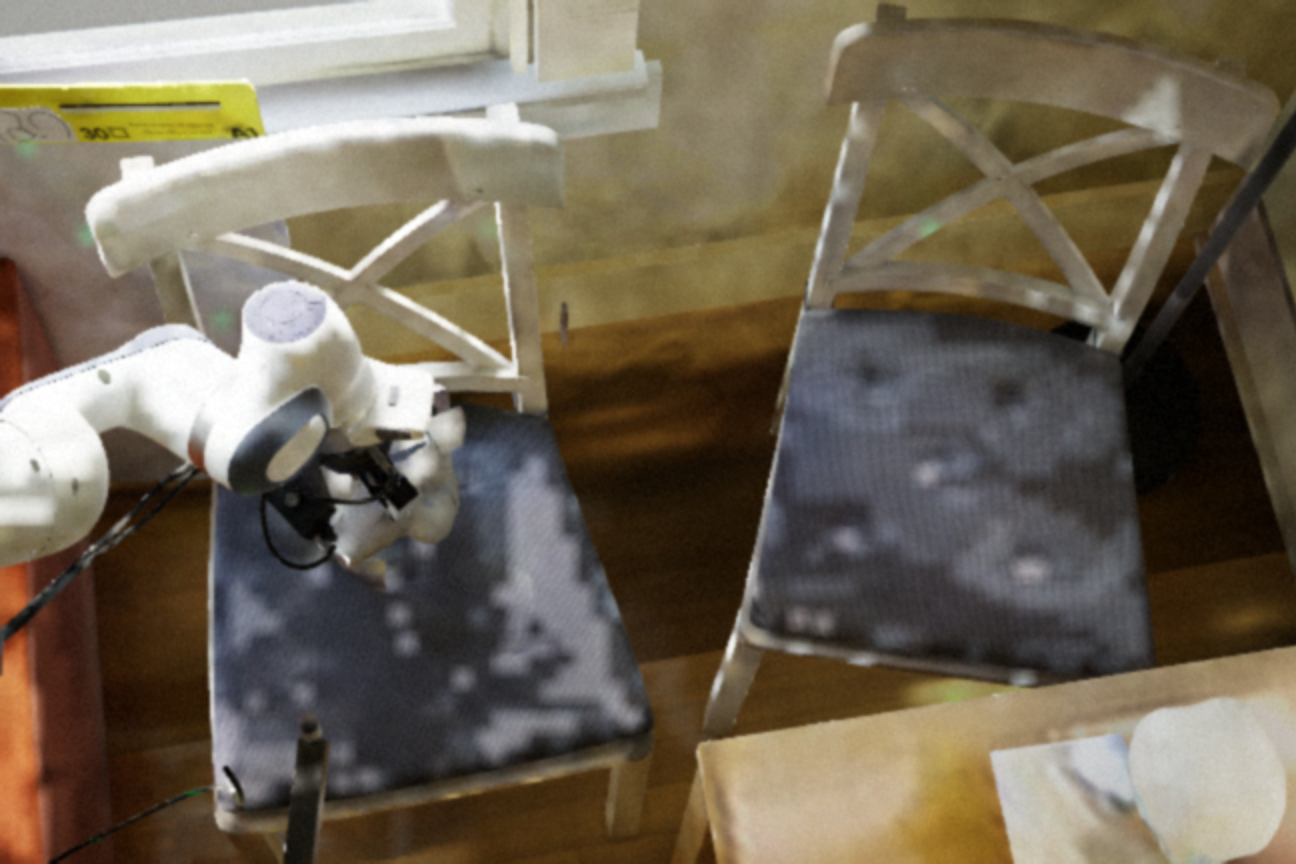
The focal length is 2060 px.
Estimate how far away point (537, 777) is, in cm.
211.5
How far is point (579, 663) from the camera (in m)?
2.132
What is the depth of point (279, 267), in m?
1.983
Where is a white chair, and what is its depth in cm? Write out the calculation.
Pixel: (989, 545)
Endpoints: (942, 676), (1064, 24)
Span in pixels = √((1064 - 942)² + (676 - 24)²) = 663 px
Real span ≈ 69.9 cm
Depth = focal length × real span / span in pixels = 2060 × 69.9 / 663 = 217.2 cm
